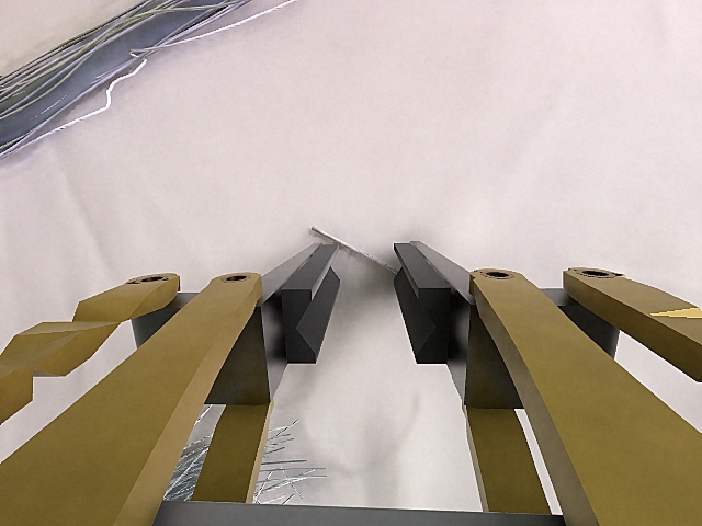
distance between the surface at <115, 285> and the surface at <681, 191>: 27.7 cm
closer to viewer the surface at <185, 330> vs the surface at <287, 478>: The surface at <185, 330>
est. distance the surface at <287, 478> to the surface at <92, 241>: 15.5 cm
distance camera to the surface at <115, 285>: 14.9 cm
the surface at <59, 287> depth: 15.1 cm
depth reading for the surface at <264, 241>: 14.5 cm
